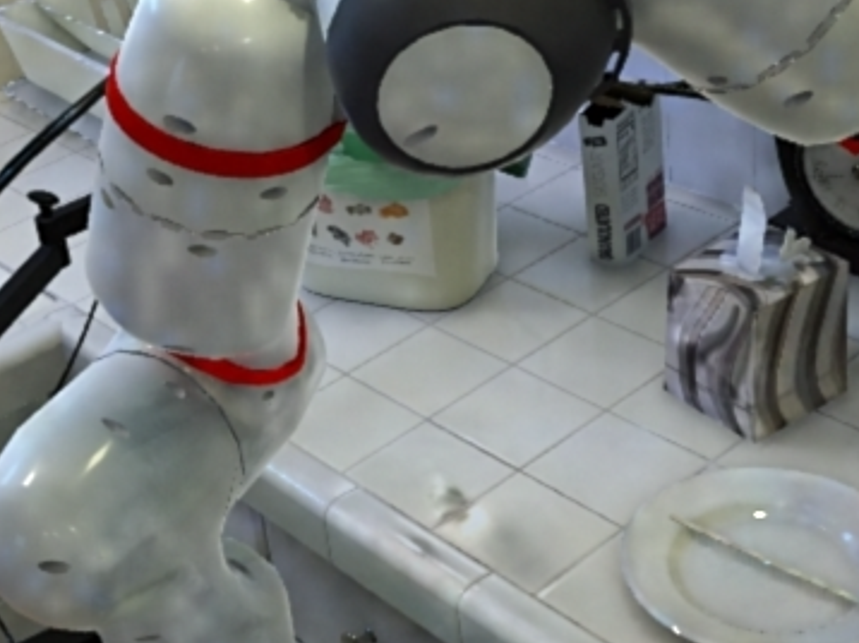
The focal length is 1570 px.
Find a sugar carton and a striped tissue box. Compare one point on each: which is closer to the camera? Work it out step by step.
Sugar carton: at (615, 128), depth ≈ 152.4 cm
Striped tissue box: at (742, 368), depth ≈ 129.1 cm
Compare the depths: 129.1 < 152.4
Closer: striped tissue box
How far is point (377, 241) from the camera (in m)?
1.548
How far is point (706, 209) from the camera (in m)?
1.671
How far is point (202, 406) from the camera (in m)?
0.829
